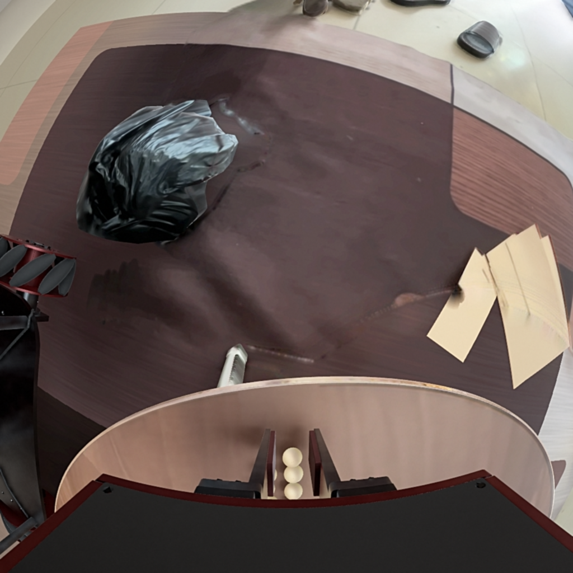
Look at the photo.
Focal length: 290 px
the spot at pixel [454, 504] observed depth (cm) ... 6.8
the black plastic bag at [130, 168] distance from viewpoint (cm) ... 35.6
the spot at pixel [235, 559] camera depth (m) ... 0.053
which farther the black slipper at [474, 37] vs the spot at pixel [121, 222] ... black slipper at [474, 37]
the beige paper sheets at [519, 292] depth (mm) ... 483
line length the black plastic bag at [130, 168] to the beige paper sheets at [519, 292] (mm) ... 758
